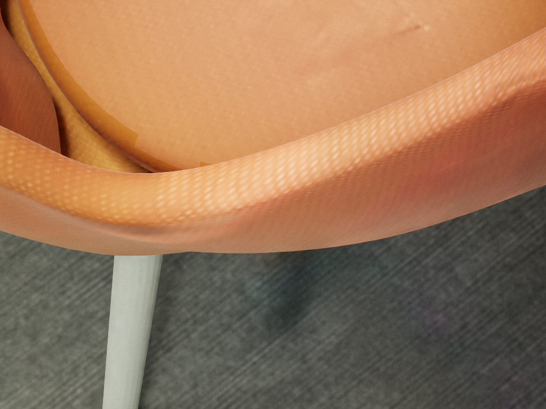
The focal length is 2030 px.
Point (292, 158) is how far from the camera? Answer in a sentence.
Answer: It's 4 feet away.
How far is point (498, 124) from me, looking through this camera? Answer in a sentence.
Answer: I'd say 4 feet.
Depth estimate for point (155, 371), please. Tell me briefly.
Answer: Depth: 6 feet.
What's the distance between point (304, 5) and point (292, 158)? Answer in a sentence.
Answer: That's roughly 1 foot.
How far does the camera sit from point (520, 365)? Tell me briefly.
Answer: Approximately 6 feet.
How far is it from point (155, 371) over to point (488, 113)? Tell me briefly.
Answer: 2 feet or so.
Point (304, 5) is how far from the camera? Tell me briefly.
Answer: 5 feet or so.
What distance separates point (36, 55) from the camera? Answer in a sentence.
Answer: The camera is 5 feet from point (36, 55).
